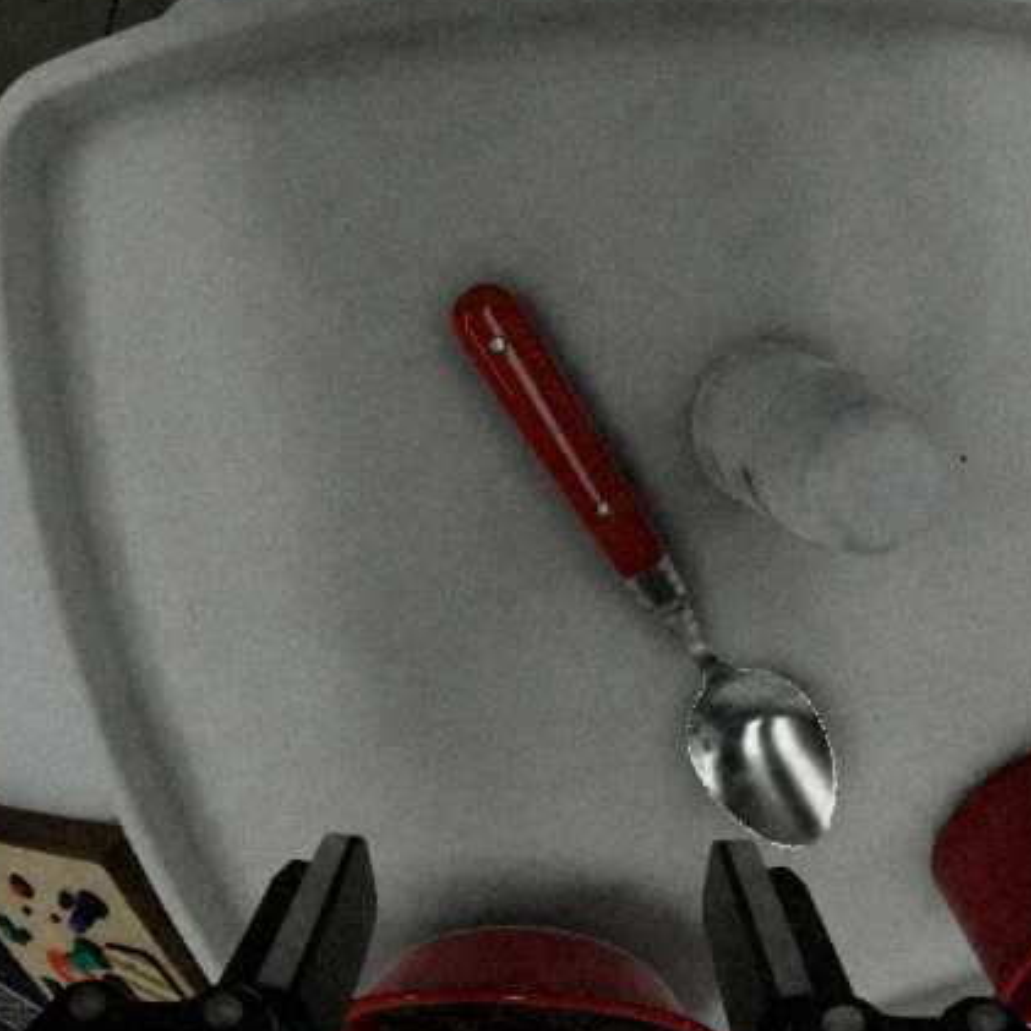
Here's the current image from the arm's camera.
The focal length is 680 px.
Input: Would you mind estimating how wide the white seasoning bottle @ 772,444 is (m)? Just the number.
Output: 0.035
Input: How far is the white seasoning bottle @ 772,444 away from the red bowl @ 635,993 (m)? Just the number.
Output: 0.187
Input: Now determine: the red bowl or the white seasoning bottle @ 772,444, which is farther from the camera?
Output: red bowl
